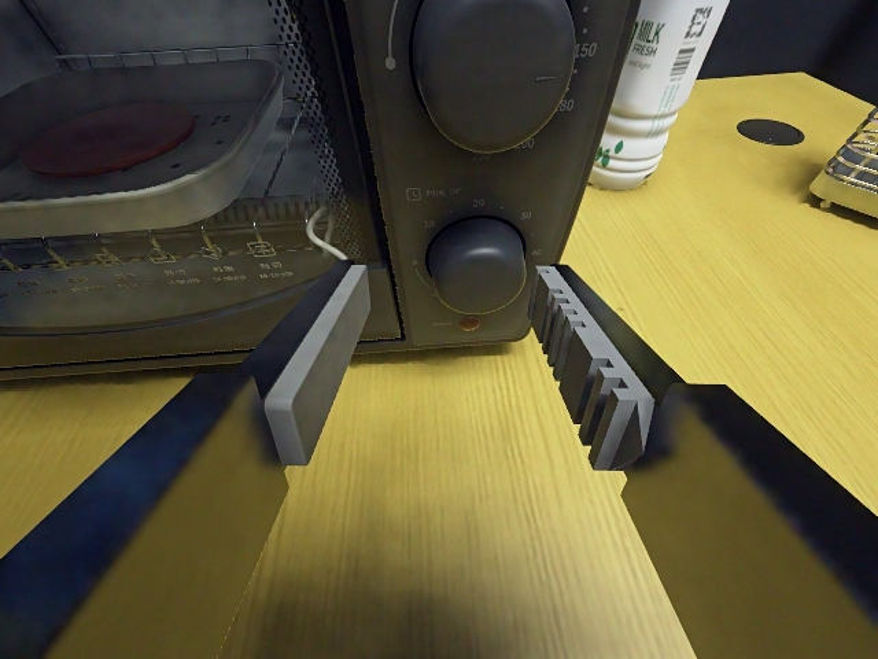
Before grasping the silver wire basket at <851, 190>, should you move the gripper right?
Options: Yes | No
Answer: Yes
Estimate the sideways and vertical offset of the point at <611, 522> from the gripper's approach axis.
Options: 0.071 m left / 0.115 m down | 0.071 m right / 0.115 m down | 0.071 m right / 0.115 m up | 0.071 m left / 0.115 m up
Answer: 0.071 m right / 0.115 m down
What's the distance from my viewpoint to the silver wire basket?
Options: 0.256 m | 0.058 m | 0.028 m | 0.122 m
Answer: 0.256 m
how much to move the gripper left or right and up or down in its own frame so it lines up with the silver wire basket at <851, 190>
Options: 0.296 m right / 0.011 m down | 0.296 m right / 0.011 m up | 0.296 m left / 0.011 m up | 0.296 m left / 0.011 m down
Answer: 0.296 m right / 0.011 m down
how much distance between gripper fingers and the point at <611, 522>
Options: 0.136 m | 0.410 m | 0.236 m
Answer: 0.136 m
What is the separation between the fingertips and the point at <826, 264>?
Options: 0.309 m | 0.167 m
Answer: 0.309 m
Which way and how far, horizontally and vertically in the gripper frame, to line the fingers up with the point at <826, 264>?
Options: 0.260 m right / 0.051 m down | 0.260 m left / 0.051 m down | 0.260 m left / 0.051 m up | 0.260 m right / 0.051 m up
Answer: 0.260 m right / 0.051 m down
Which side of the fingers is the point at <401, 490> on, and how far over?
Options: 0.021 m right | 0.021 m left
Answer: 0.021 m left
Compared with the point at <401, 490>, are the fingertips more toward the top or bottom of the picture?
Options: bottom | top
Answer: top
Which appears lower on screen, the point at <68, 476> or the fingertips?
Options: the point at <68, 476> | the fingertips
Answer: the point at <68, 476>
